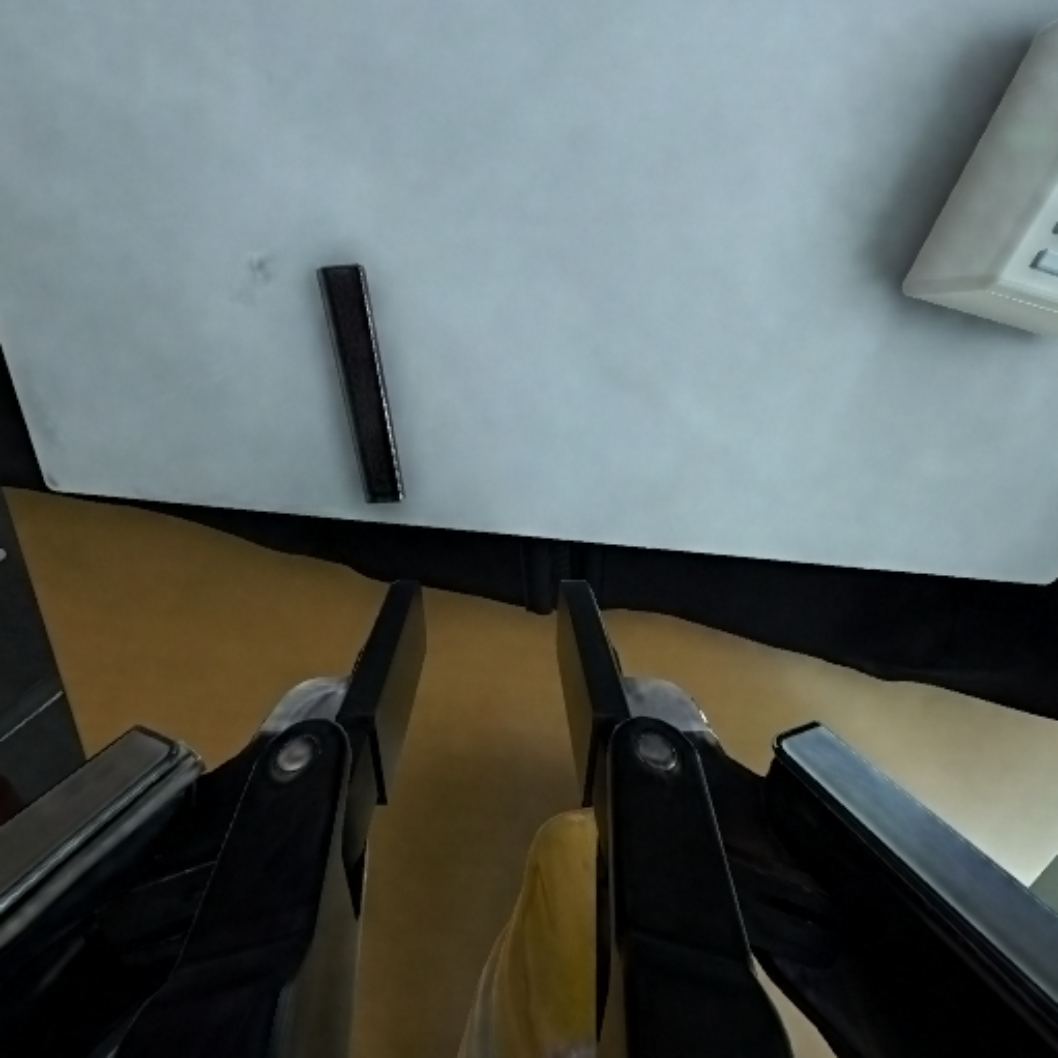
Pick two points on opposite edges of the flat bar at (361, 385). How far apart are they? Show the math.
True size ≈ 5.8 cm
Edges: (339, 265), (383, 503)
Apparent size = √((383 − 339)² + (503 − 265)²) = 242 px
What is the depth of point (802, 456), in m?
0.110
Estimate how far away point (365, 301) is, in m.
0.093
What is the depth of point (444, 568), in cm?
12.4
